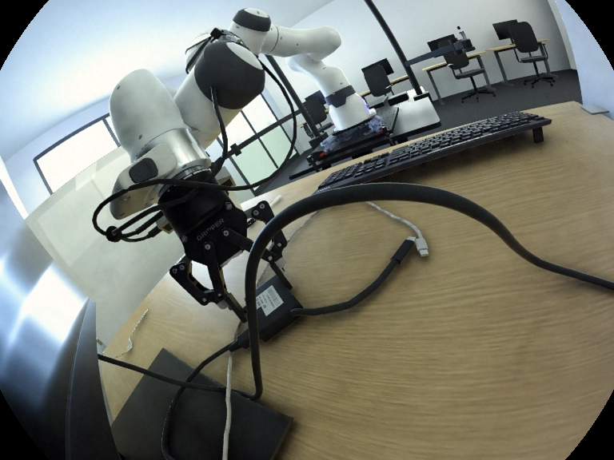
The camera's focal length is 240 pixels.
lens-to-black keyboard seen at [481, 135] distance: 27 cm
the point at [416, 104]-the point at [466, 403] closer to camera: The point at [466, 403]
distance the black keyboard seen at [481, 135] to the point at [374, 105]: 123 cm
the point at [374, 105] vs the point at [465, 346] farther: The point at [374, 105]
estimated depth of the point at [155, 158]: 19 cm
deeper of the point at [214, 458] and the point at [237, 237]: The point at [237, 237]
